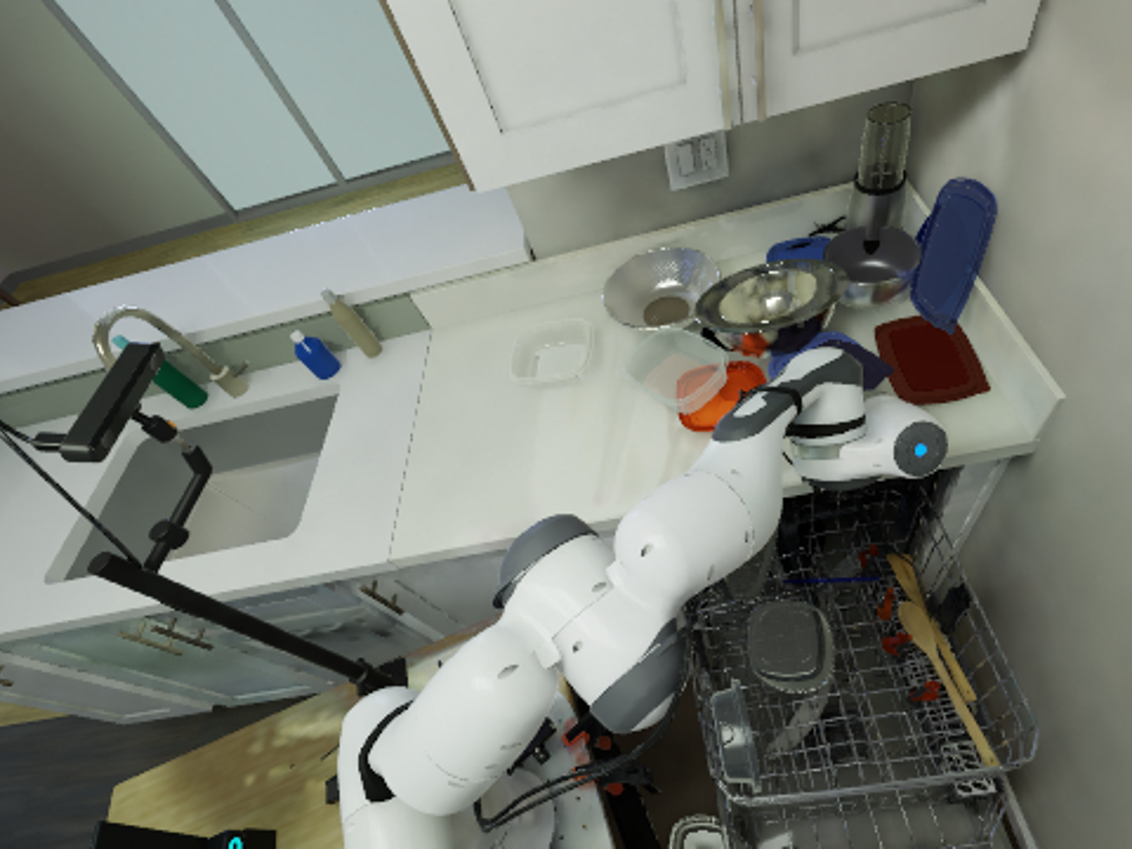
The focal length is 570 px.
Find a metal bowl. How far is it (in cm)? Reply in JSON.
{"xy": [663, 274], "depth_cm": 131.5}
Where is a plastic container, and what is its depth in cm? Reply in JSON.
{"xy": [803, 645], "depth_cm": 106.9}
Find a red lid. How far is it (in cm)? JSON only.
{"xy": [946, 357], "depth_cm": 102.8}
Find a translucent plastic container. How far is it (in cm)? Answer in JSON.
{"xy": [670, 354], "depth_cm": 119.5}
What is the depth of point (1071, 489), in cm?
85.8
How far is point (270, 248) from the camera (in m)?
1.54
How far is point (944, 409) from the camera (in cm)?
98.4
